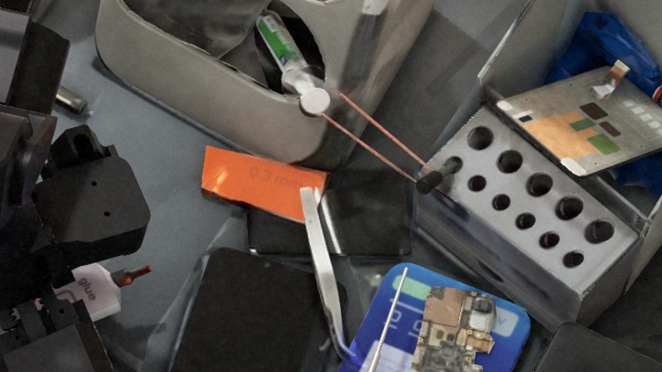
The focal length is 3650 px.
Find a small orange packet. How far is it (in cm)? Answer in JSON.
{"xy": [274, 199], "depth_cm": 221.0}
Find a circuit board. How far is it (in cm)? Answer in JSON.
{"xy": [464, 319], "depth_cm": 218.0}
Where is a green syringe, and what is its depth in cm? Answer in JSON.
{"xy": [303, 75], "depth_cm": 217.2}
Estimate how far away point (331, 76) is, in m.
2.151
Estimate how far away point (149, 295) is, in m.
2.186
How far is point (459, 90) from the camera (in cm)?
226.1
